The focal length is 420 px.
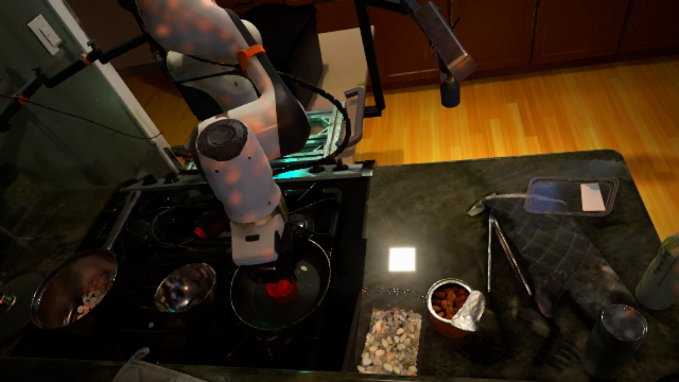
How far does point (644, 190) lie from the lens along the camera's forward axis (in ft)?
6.182

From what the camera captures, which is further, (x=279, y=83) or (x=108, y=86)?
(x=108, y=86)

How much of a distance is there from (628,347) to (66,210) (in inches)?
55.54

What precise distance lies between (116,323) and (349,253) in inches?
19.67

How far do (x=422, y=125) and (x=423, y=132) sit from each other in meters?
0.059

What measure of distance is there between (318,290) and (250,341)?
6.88 inches

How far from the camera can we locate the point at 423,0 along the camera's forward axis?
2.263m

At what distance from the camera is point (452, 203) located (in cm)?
94.7

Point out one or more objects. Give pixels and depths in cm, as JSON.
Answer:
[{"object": "clear plastic lid", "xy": [586, 204], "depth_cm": 83.7}, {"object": "pot", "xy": [74, 279], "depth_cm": 92.2}]

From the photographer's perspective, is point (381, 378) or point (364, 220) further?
point (364, 220)

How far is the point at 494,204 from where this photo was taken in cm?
90.1

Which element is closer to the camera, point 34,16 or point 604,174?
point 604,174

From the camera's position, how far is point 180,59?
3.438ft

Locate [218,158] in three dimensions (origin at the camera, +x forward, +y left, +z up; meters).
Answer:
(0.530, 0.154, 0.041)

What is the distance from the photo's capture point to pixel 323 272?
82.3 cm

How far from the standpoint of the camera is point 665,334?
0.675 metres

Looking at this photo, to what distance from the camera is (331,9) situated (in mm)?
2361

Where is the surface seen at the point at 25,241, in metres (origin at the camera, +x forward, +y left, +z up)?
(1.211, 0.910, -0.146)
